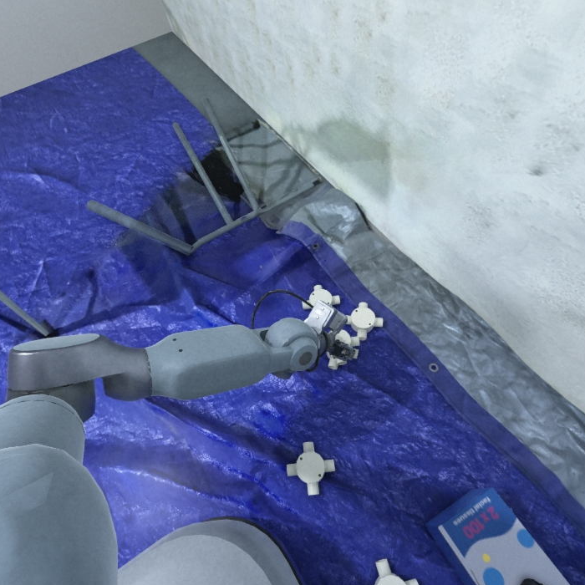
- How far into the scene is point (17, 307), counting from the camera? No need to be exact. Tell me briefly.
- From the lens, point (17, 307) is about 114 centimetres away.
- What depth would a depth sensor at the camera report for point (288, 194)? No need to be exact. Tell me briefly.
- Point (288, 194) appears at a camera distance of 127 centimetres.
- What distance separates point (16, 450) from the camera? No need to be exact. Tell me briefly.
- The range from the camera to point (16, 450) is 19 centimetres.
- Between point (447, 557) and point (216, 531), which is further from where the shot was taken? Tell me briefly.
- Comparing how far point (216, 531) and point (447, 557) are from the camera, the farther is point (447, 557).
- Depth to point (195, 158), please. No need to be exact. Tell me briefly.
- Measured from the camera, point (195, 158) is 143 centimetres away.
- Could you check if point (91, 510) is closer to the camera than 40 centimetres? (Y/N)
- Y
